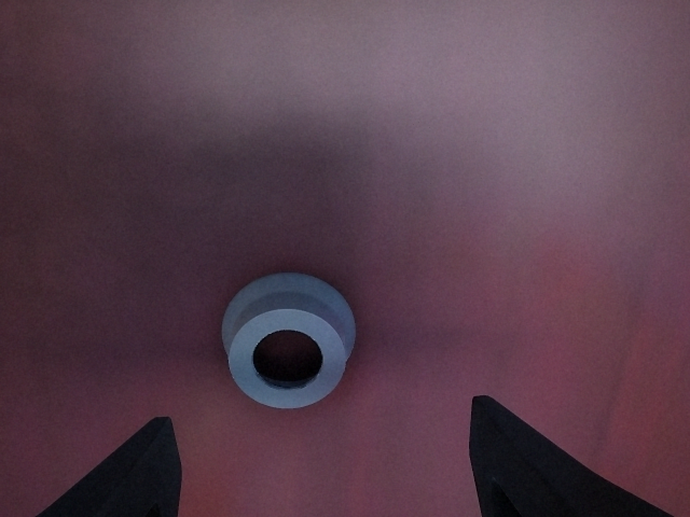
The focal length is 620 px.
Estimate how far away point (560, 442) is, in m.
0.199
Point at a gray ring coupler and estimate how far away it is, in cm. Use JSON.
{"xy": [244, 319], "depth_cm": 16.2}
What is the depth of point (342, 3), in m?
0.144
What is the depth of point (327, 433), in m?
0.192
